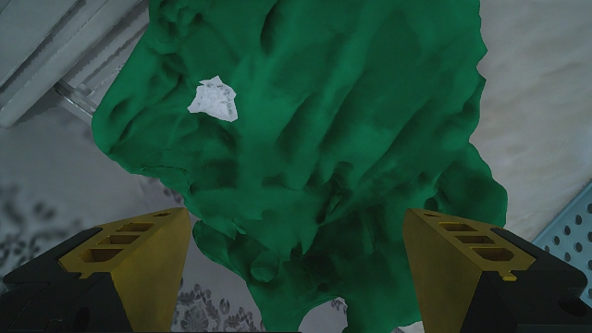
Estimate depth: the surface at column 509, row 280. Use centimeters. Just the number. 9.0
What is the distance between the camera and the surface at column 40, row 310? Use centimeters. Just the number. 7.7
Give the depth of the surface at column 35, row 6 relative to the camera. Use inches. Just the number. 7.5
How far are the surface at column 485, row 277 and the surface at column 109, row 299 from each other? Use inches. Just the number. 3.8
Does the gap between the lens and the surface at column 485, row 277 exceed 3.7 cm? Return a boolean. True
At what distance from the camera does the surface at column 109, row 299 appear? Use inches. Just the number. 3.7
